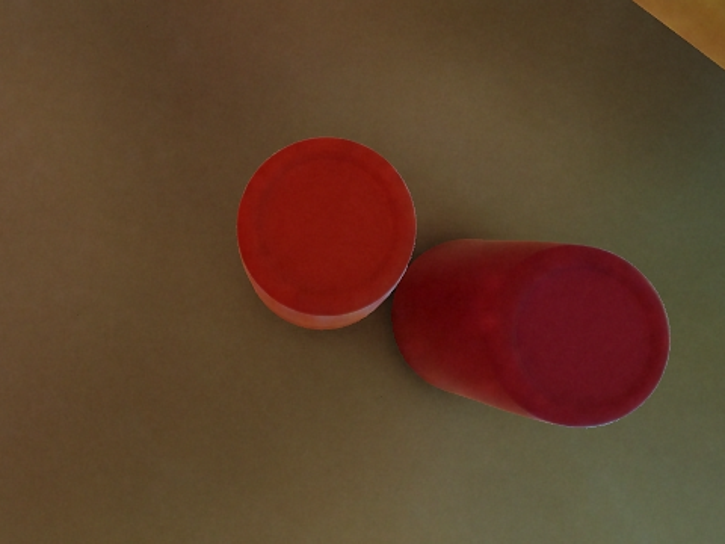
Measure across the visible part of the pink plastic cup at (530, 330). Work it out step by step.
Actual span ~ 5.3 cm
Edges: (514, 413), (548, 242)
Apparent span = sqrt((548 - 514)**2 + (413 - 242)**2) = 174 px
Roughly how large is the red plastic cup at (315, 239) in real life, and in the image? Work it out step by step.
Actual span ~ 5.5 cm
Edges: (259, 296), (391, 164)
Apparent span = sqrt((391 - 259)**2 + (296 - 164)**2) = 187 px
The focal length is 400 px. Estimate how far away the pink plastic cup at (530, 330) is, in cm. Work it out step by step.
Depth = focal length * actual span / apparent span = 400 * 5.3 / 174 = 12.2 cm
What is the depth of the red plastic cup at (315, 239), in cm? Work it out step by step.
Depth = focal length * actual span / apparent span = 400 * 5.5 / 187 = 11.8 cm
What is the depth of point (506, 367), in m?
0.111
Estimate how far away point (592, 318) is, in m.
0.112
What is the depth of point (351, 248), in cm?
11.3
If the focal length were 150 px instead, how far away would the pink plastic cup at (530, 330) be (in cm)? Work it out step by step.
Depth = focal length * actual span / apparent span = 150 * 5.3 / 174 = 4.6 cm
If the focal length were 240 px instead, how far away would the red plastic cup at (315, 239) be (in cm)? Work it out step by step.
Depth = focal length * actual span / apparent span = 240 * 5.5 / 187 = 7.1 cm
